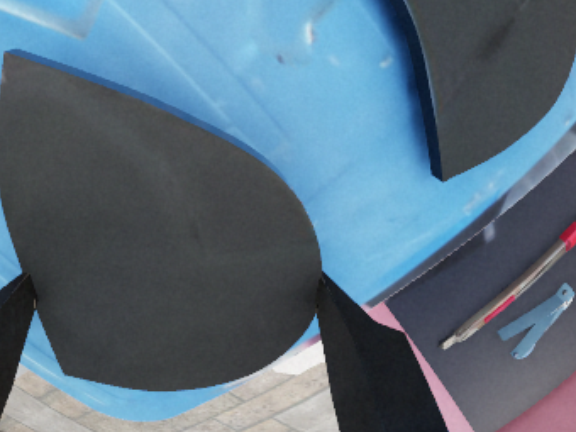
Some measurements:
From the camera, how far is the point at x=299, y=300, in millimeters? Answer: Around 105 millimetres.
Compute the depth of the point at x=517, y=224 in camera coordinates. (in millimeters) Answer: Around 204 millimetres.
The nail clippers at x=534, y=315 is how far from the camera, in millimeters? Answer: Around 248 millimetres.
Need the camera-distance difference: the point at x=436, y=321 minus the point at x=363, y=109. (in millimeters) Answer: Around 117 millimetres.
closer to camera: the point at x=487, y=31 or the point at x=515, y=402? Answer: The point at x=487, y=31.
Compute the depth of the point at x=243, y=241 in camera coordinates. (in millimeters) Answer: Around 92 millimetres.
